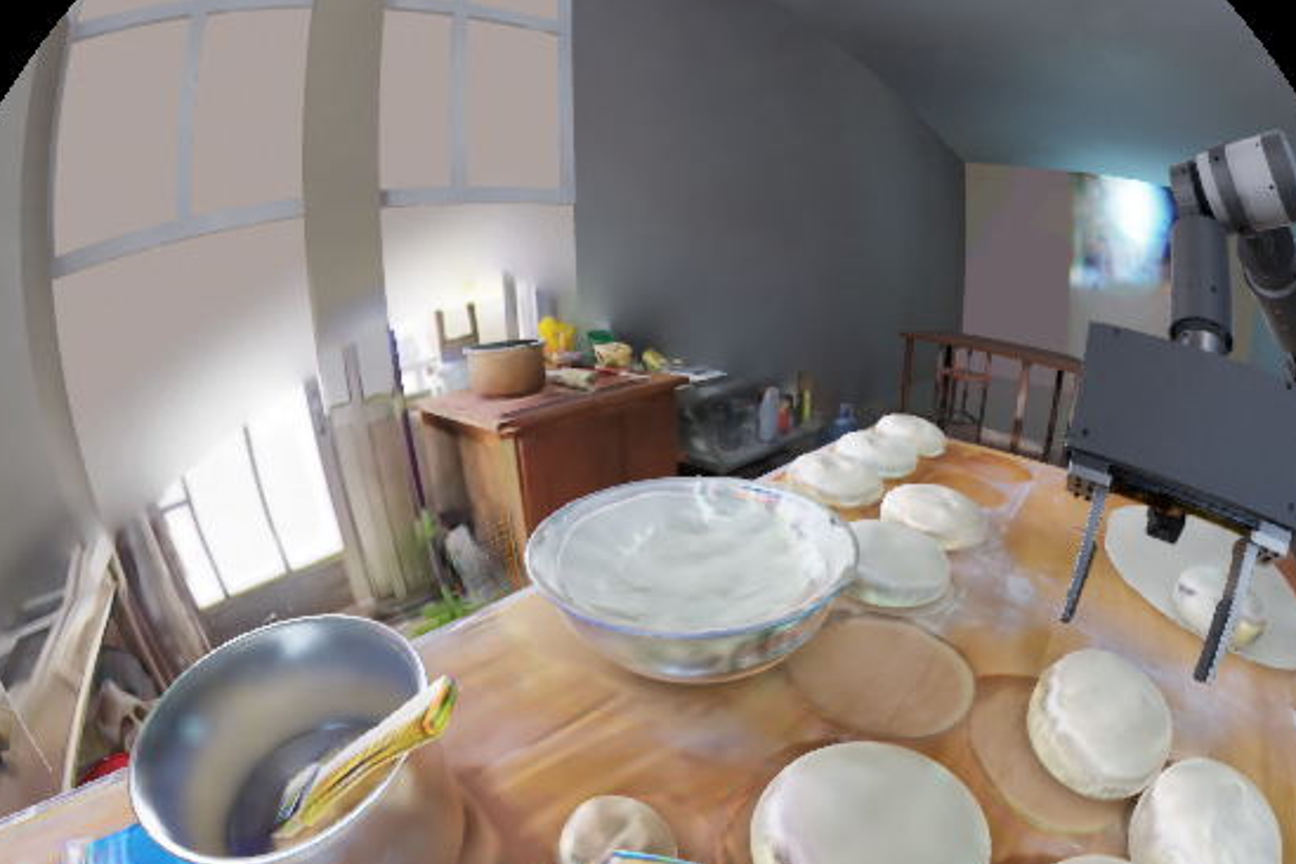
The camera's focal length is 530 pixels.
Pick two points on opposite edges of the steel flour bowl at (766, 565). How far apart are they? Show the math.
Physical size ~ 17.6 cm
Edges: (531, 579), (852, 579)
Apparent size = 852 - 531 = 321 px
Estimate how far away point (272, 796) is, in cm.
17.6
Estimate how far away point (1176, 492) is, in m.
0.179
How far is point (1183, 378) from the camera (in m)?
0.176
